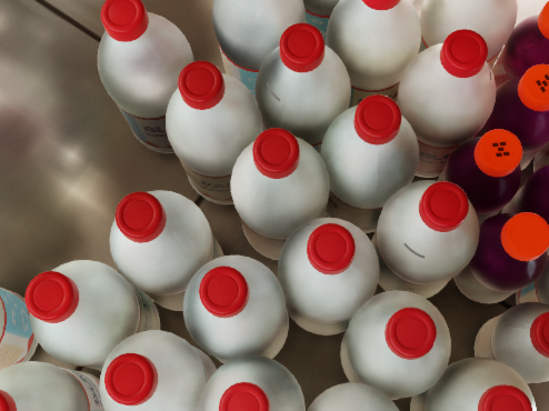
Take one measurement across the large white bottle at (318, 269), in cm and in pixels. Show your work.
Physical size ≈ 6.5 cm
Edge pixels: (284, 243), (364, 303)
Size in pixels = sqrt((364 - 284)^2 + (303 - 243)^2) = 100 px
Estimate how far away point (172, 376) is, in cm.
59.3
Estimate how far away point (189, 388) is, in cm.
60.8
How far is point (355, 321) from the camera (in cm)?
63.2
